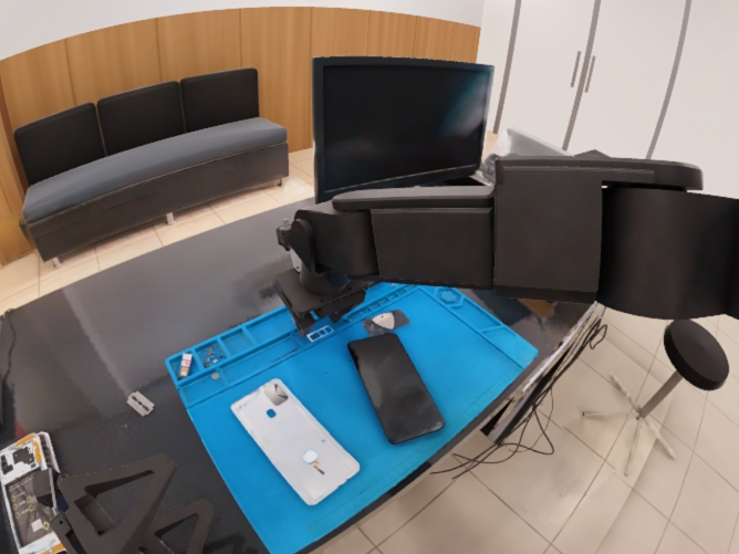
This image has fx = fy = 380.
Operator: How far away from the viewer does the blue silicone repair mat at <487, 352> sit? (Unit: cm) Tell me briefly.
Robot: Roughly 52.5 centimetres.
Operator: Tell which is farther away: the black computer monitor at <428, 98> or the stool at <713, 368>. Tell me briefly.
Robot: The stool, it's more distant.
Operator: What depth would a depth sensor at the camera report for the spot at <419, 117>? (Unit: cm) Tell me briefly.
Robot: Roughly 71.2 centimetres.
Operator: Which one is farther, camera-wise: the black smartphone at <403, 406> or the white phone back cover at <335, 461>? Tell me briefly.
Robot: the black smartphone
